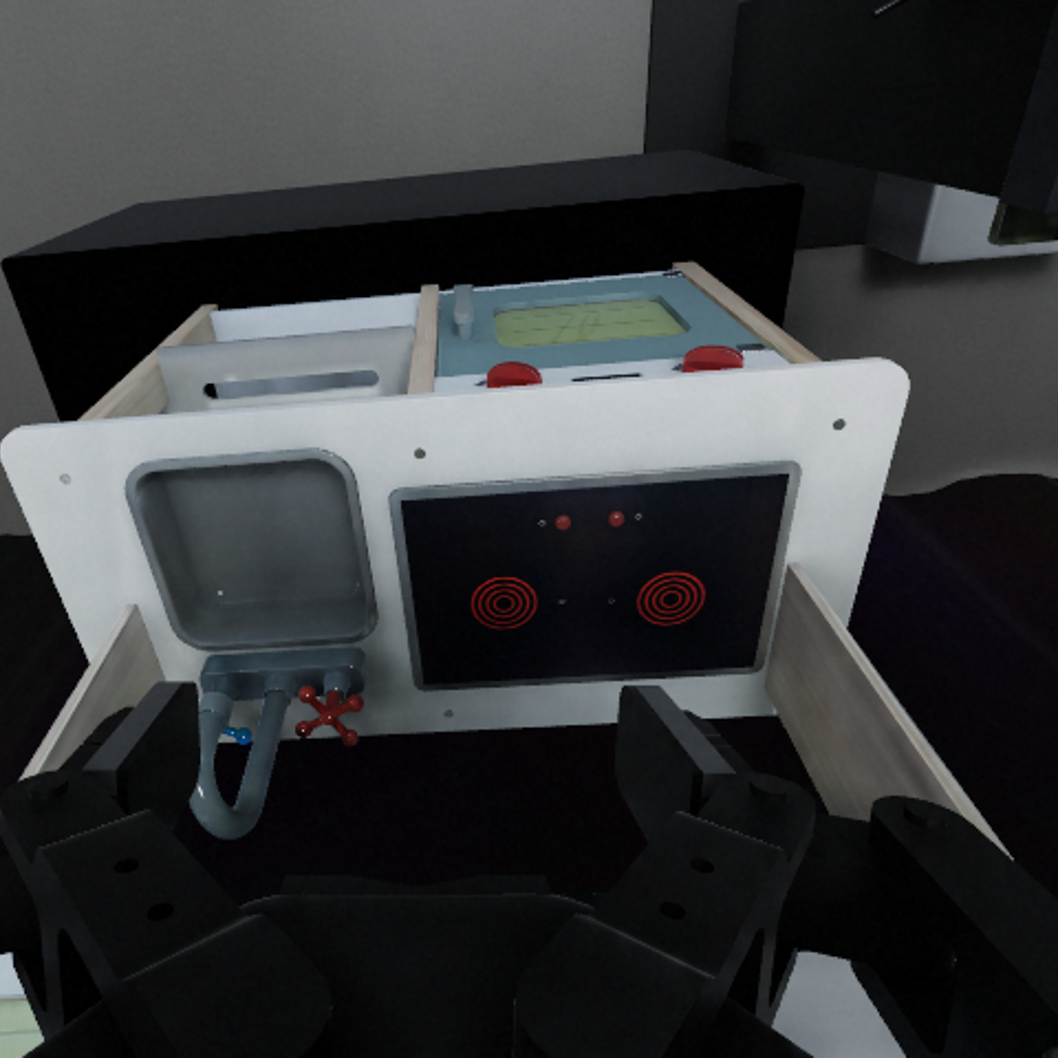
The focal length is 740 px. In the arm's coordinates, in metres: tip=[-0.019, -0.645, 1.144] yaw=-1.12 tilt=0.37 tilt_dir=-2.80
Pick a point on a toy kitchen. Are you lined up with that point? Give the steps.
Toy kitchen: at (635, 422)
Where the gripper would land: (440, 163)
Offset right in the image ≈ 0.136 m
Offset up in the image ≈ -0.076 m
Image right, in the arm's axes = (cos(yaw), sin(yaw)) = (cos(-1.12), sin(-1.12)) = (0.436, -0.900)
Image up, in the arm's axes = (-sin(yaw), cos(yaw)) = (0.900, 0.436)
Move = offset right × image right + offset up × image up = 0.136 × (0.436, -0.900) + (-0.076) × (0.900, 0.436) = (-0.009, -0.156) m
Goal = tip + move = (-0.019, -0.645) + (-0.009, -0.156) = (-0.028, -0.801) m
Distance to move = √((-0.009)² + (-0.156)²) = 0.156 m
Lined up (within 0.02 m)? 0.156 ≥ 0.02, so no
